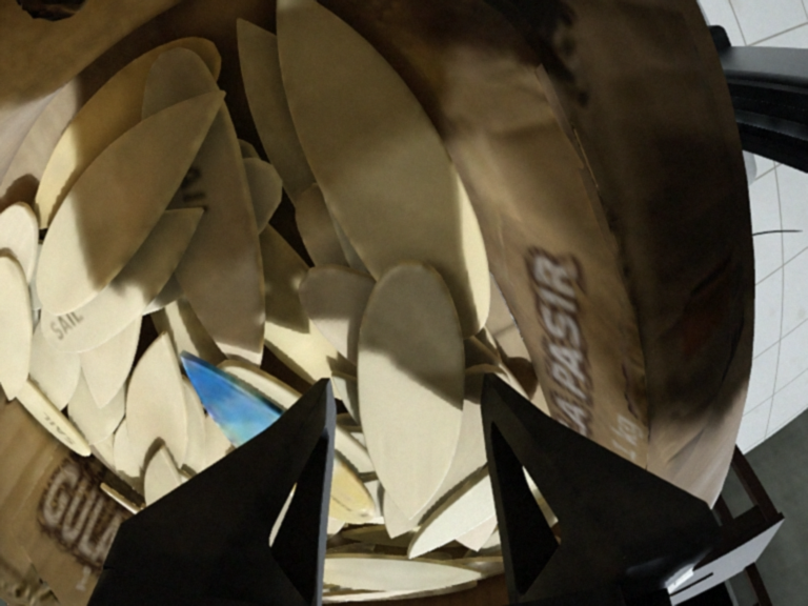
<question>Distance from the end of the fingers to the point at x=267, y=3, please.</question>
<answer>120 mm</answer>
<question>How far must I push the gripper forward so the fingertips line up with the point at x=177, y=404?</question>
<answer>12 mm</answer>
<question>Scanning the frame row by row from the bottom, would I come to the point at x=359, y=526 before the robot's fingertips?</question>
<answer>yes</answer>
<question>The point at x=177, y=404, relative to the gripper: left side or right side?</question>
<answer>left</answer>
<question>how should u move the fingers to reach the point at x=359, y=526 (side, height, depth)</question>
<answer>left: 27 mm, down: 133 mm and forward: 25 mm</answer>
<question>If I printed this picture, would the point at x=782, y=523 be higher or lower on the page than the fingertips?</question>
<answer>lower</answer>
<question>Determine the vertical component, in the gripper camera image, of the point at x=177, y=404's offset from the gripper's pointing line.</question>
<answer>down: 22 mm</answer>
